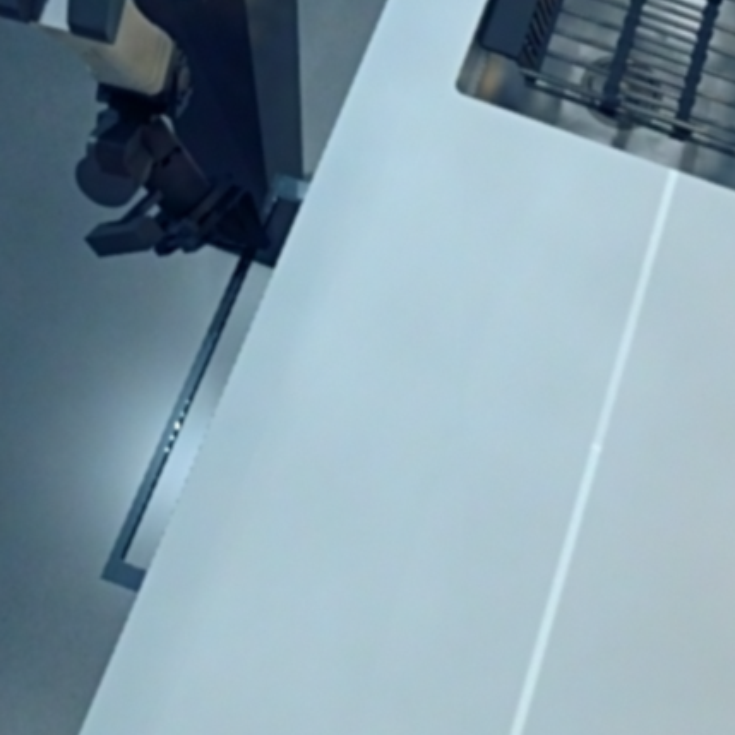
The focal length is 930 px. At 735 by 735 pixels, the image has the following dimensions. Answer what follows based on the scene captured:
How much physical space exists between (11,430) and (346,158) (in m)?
1.018

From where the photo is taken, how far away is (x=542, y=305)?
88.3 cm

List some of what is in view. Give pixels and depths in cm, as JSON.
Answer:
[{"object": "dishwasher door", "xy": [115, 567], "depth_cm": 94.7}]

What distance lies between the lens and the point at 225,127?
1.260 m

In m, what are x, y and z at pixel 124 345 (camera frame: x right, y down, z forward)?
(-0.440, -0.042, 1.715)

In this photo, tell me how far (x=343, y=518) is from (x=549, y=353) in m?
0.244

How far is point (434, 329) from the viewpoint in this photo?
34.32 inches

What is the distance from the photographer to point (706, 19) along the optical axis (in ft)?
3.513

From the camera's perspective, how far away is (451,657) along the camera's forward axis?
2.635ft

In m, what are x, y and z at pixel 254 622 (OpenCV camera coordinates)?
(-0.094, 0.213, 0.802)

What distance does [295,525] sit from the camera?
82.3 cm

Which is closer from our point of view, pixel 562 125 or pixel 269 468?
pixel 269 468

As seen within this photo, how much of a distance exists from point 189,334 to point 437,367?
94.8 cm

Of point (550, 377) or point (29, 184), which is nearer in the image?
point (550, 377)

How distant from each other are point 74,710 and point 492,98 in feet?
3.820

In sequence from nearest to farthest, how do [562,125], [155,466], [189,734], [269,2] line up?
1. [189,734]
2. [155,466]
3. [269,2]
4. [562,125]

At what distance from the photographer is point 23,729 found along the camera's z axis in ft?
5.106

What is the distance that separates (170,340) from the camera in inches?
67.76
